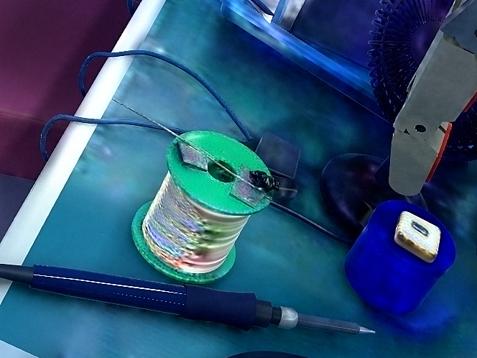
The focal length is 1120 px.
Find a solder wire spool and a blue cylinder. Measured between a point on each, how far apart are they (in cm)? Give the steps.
Solder wire spool: pixel (189, 227), depth ≈ 64.8 cm
Blue cylinder: pixel (402, 282), depth ≈ 70.3 cm
Gap across the image ≈ 13.5 cm
Depth gap = 70.3 - 64.8 = 5.5 cm
Total distance = √(gap across the image² + depth gap²) = √(13.5² + 5.5²) = 14.6 cm
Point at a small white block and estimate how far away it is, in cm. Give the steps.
Location: (413, 237)
Opposite edges: (396, 226), (438, 247)
Size in the image = √((438 - 396)² + (247 - 226)²) = 47 px
Actual size ≈ 2.9 cm
Depth = focal length · actual size / size in the image = 1120 · 2.9 / 47 = 69.1 cm
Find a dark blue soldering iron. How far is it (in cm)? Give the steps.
Location: (114, 292)
Opposite edges: (185, 318), (189, 284)
Size in the image = √((189 - 185)² + (318 - 284)²) = 34 px
Actual size ≈ 1.9 cm
Depth = focal length · actual size / size in the image = 1120 · 1.9 / 34 = 62.6 cm
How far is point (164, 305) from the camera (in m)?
0.63
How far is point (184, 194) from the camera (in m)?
0.64
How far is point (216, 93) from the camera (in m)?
0.80
